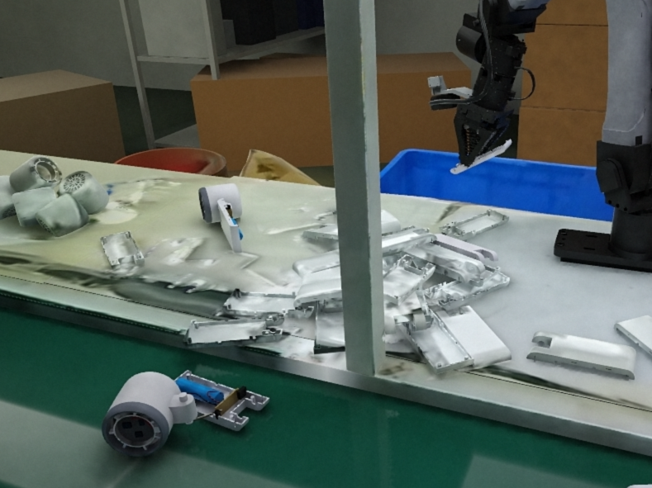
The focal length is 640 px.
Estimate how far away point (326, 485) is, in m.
0.53
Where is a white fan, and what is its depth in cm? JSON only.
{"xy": [133, 417], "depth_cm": 54.5}
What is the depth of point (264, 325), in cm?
69.4
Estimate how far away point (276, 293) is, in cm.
76.0
